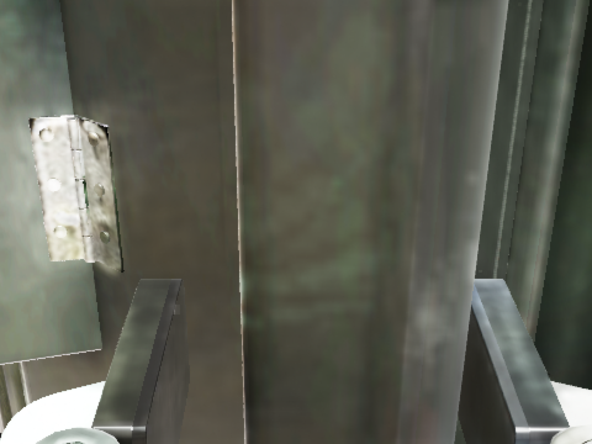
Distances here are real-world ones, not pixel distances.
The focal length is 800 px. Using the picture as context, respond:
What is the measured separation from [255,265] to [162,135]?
93 millimetres

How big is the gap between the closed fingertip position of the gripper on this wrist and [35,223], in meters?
0.109

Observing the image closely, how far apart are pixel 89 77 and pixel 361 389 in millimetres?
127

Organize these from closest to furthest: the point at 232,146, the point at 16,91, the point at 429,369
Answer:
the point at 429,369, the point at 232,146, the point at 16,91

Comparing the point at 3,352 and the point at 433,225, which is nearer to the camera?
the point at 433,225

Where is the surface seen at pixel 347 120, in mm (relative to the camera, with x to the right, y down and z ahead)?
(5, -11, 84)

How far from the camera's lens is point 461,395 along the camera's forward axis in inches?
5.09

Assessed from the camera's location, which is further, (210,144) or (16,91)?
(16,91)

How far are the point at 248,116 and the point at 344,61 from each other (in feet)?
0.051

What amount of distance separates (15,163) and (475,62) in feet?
0.499

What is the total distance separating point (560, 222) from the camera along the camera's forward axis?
25.8 centimetres

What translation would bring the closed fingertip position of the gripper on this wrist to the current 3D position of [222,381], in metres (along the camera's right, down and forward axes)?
(-0.023, 0.024, 0.067)

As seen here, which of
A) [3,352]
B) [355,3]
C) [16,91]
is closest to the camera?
[355,3]

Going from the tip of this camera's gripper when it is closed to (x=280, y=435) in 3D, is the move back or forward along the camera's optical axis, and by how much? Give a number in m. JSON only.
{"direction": "back", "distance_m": 0.027}

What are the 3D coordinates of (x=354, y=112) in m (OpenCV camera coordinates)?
(0.006, -0.011, 0.084)

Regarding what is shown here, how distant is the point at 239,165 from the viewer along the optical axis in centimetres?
9.6

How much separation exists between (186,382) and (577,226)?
160 mm

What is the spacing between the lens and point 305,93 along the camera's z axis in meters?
0.086

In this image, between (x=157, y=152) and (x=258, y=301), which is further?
(x=157, y=152)

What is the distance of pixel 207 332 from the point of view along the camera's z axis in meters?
0.202

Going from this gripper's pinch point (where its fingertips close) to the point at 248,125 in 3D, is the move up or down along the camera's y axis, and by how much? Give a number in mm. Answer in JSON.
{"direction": "up", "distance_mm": 29}

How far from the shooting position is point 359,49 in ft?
0.264

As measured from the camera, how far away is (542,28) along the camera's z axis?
0.779 ft

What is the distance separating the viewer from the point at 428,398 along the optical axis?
10.4 centimetres

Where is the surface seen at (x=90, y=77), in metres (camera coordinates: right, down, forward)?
(-0.050, -0.036, 0.196)

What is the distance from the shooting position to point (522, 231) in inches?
10.40
